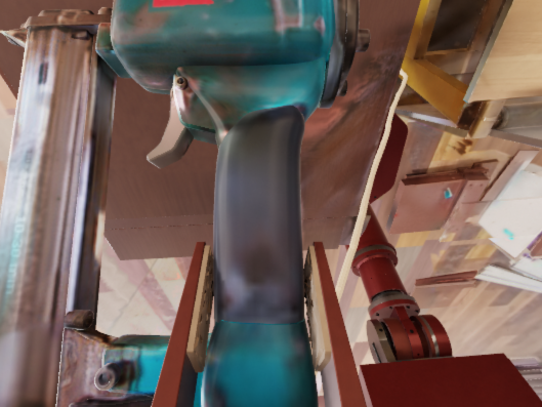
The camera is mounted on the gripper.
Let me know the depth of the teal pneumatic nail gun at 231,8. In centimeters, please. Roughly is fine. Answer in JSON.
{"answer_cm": 10}
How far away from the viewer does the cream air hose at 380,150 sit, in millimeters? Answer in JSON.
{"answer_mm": 399}
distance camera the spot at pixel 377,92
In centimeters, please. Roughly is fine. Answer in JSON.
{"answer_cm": 25}
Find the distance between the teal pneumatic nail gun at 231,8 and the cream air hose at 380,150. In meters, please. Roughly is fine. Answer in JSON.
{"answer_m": 0.34}
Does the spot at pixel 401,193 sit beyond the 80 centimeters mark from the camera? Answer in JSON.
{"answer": true}
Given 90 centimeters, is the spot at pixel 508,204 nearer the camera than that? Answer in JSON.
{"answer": false}
